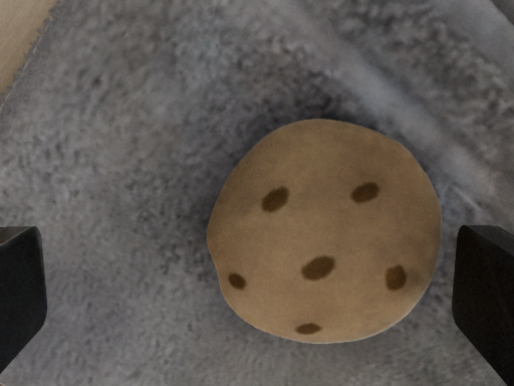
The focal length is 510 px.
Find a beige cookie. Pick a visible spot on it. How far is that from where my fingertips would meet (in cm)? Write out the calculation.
Where the fingertips would meet: at (250, 252), depth ≈ 12.2 cm
Beige cookie: at (316, 205), depth ≈ 10.4 cm
Ahead = object depth - fingertip depth = 10.4 - 12.2 = -1.8 cm
Right of the fingertips ≈ 1.4 cm
Down from the fingertips ≈ -1.2 cm
Total distance = sqrt(ahead^2 + right^2 + down^2) = sqrt((-1.8)^2 + 1.4^2 + (-1.2)^2) = 2.6 cm
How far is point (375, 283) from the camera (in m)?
0.106
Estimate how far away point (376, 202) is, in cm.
10.4
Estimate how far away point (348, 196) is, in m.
0.104
